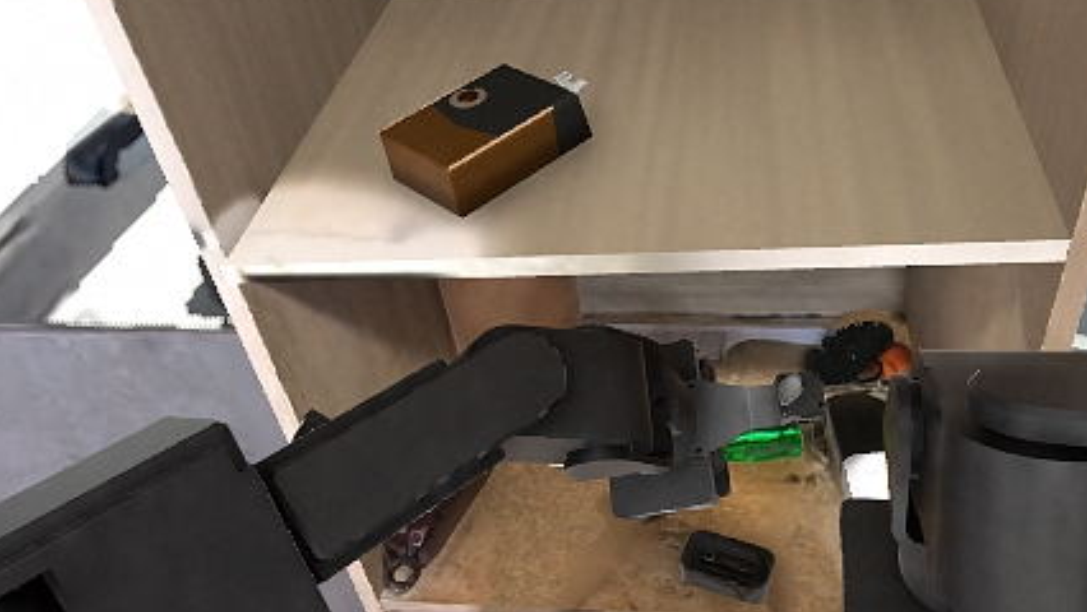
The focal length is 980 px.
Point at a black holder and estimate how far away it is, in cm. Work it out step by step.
Position in the image: (751, 595)
Opposite edges: (681, 552), (772, 580)
Span in pixels = sqrt((772 - 681)**2 + (580 - 552)**2) = 95 px
Actual span ~ 6.2 cm
Distance from the camera = focal length * actual span / span in pixels = 980 * 6.2 / 95 = 64.0 cm
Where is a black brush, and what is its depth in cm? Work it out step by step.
Position in the image: (850, 358)
Opposite edges: (851, 324), (863, 385)
Span in pixels = sqrt((863 - 851)**2 + (385 - 324)**2) = 62 px
Actual span ~ 5.0 cm
Distance from the camera = focal length * actual span / span in pixels = 980 * 5.0 / 62 = 79.0 cm
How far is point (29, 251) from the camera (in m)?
0.825
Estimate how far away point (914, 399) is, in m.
0.341
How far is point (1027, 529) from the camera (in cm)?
27.0
